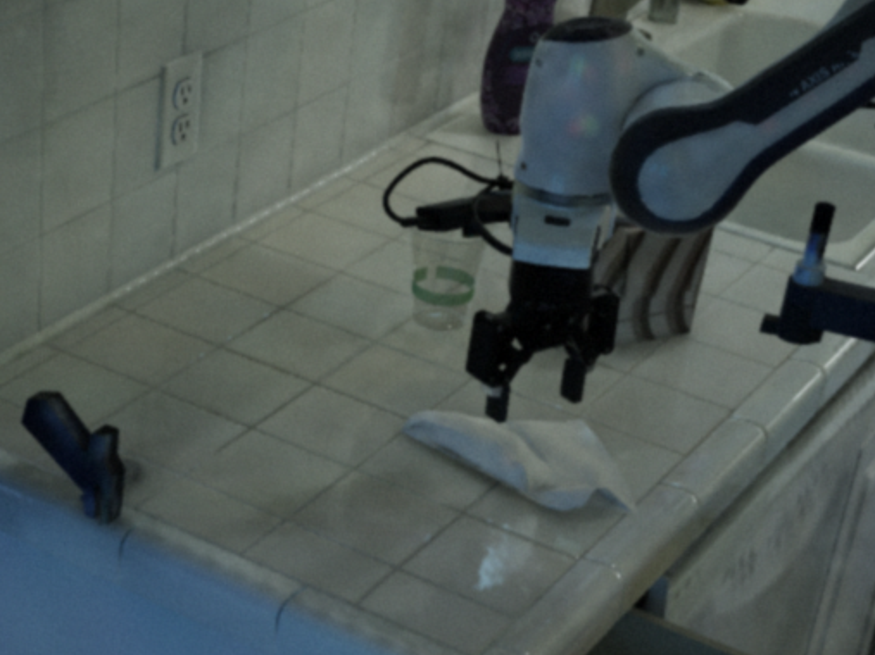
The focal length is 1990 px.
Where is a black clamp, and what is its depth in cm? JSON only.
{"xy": [94, 459], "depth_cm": 166.1}
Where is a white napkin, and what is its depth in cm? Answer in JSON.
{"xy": [544, 449], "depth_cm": 182.6}
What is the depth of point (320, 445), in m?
1.82
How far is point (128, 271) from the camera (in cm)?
205.2
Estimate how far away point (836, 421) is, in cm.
210.4
